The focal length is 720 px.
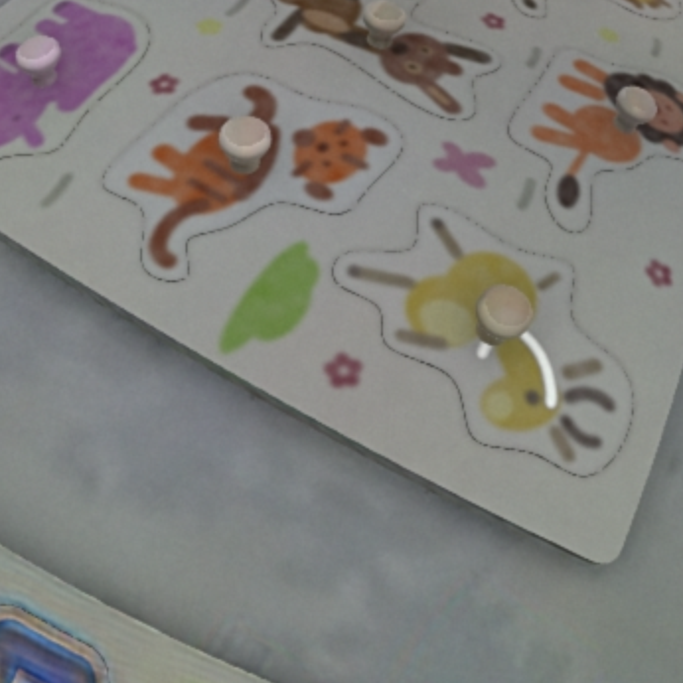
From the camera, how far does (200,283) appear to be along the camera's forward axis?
157 millimetres

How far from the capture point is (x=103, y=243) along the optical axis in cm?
15.8

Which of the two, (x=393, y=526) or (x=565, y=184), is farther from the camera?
(x=565, y=184)

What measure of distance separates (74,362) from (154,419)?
0.023 meters

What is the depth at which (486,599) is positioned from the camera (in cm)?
14.0

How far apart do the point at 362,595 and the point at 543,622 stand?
3.9cm

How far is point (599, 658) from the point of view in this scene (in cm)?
13.6

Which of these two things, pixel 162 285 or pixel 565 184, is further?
pixel 565 184

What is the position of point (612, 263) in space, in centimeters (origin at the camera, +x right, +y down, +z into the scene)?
(6.9, -1.9, 17.2)

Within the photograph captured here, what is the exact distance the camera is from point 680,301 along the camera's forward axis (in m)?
0.170

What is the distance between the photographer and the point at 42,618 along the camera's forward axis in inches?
4.80

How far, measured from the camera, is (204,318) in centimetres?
15.3

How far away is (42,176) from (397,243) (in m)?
0.089

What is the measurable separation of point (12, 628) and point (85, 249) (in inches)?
3.31

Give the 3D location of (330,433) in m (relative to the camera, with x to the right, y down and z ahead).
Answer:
(-0.002, 0.019, 0.149)

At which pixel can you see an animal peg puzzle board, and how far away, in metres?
(275,297), 0.157 metres

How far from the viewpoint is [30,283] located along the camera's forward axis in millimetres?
159
